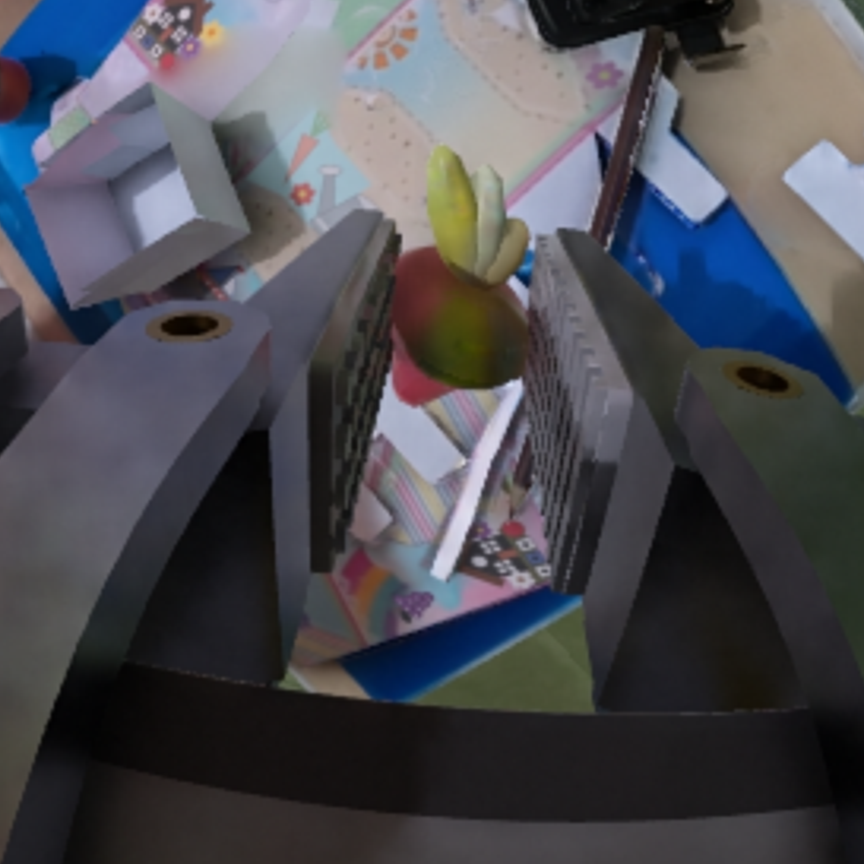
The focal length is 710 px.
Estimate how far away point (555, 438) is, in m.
0.072
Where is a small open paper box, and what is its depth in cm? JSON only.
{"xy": [137, 232], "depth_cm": 25.5}
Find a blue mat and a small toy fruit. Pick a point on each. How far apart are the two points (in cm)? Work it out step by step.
Blue mat: at (61, 26), depth ~ 25.3 cm
Small toy fruit: at (463, 273), depth ~ 10.0 cm
Gap in the image plane ~ 21.2 cm
Depth gap = 25.3 - 10.0 = 15.3 cm
Total distance = sqrt(gap in the image plane**2 + depth gap**2) = sqrt(21.2**2 + 15.3**2) = 26.1 cm
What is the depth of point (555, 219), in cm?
23.3
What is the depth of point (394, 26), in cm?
23.1
